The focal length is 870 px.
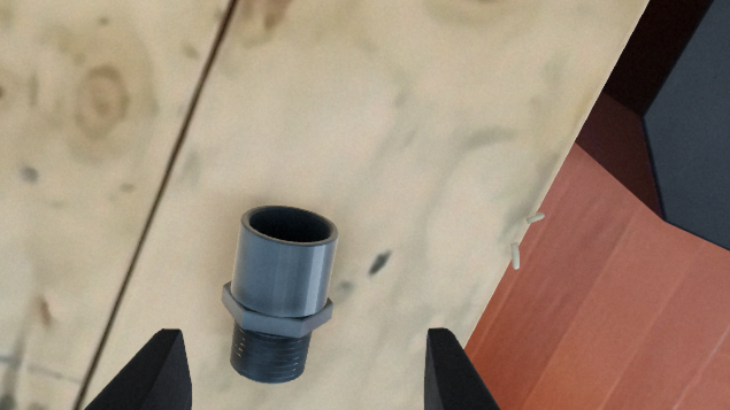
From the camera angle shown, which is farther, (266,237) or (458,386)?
(266,237)

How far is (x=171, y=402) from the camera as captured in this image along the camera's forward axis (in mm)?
114

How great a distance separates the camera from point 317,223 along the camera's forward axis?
0.234 meters

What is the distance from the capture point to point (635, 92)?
64.0 centimetres

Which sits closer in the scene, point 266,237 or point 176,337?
point 176,337

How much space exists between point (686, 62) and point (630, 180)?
123 mm

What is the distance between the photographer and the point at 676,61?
60.7 centimetres

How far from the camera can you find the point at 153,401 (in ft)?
0.342

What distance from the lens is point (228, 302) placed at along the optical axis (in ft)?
0.748

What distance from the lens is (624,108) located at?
648mm

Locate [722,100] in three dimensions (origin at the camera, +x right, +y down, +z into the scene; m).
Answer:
(0.254, -0.074, 0.621)

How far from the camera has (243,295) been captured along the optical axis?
0.222 meters

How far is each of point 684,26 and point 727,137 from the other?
8.8 cm

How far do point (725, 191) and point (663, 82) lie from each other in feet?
0.338

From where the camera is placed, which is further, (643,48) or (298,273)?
(643,48)

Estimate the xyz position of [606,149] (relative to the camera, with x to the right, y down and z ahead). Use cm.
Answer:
(20.4, -4.7, 73.7)

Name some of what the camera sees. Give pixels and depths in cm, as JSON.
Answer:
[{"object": "gray adapter", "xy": [292, 239], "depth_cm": 23.8}]

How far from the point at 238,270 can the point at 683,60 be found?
1.558 feet
